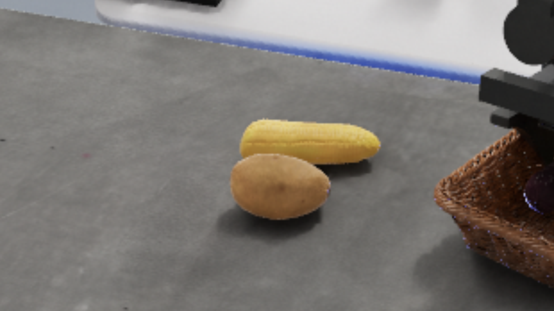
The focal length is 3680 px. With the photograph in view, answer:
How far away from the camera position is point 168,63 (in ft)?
12.19

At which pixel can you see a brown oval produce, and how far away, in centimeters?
[276,199], 343.4 centimeters

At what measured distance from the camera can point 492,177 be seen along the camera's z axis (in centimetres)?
343.4

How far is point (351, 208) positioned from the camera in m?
3.48

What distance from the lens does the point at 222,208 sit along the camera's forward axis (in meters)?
3.48

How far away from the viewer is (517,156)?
3465mm

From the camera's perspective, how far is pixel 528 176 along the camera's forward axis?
346.6cm

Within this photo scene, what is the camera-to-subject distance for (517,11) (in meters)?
3.29

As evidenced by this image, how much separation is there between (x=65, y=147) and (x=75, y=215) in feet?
0.41

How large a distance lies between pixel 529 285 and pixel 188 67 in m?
0.52

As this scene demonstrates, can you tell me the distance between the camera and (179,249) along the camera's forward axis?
3.42 metres

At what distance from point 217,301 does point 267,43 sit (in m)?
0.47

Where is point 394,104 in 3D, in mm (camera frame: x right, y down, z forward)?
(116, -50, 3641)

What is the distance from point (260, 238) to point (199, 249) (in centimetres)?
5.9

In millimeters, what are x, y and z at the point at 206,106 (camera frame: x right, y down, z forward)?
(-70, -49, 3643)
